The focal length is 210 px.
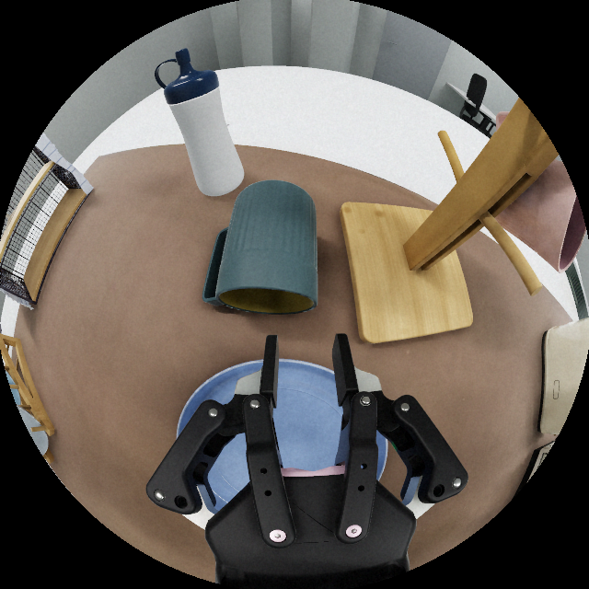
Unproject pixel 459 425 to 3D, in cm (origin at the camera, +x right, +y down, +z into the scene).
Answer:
(20.8, 16.5, 16.2)

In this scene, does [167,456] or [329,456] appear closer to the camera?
[167,456]

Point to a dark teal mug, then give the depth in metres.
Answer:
[263,259], 0.129 metres

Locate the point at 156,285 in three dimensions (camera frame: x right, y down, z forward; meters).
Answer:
(-0.164, -0.010, 0.209)

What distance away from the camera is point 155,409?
16.8cm

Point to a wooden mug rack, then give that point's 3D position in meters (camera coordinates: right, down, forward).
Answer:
(416, 247), at (0.126, -0.049, 0.183)

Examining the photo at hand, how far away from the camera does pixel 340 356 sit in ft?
0.339

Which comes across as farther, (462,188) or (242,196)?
(242,196)

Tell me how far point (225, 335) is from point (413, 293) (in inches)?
7.86

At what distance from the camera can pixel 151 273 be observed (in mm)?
213

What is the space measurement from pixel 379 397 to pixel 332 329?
0.116 meters

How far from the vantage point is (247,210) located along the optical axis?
14.6 cm

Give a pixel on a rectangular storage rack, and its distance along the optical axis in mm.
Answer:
(86, 190), 259 mm

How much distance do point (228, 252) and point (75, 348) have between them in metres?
0.312

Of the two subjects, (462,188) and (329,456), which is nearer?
(462,188)

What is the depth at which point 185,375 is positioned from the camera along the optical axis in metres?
0.182

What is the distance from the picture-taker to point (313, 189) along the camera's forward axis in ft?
0.822

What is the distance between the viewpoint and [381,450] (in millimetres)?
143

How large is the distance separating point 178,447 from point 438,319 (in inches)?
9.63

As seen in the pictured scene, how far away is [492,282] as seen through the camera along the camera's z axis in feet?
0.719

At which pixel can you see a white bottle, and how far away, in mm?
(197,132), 150 mm
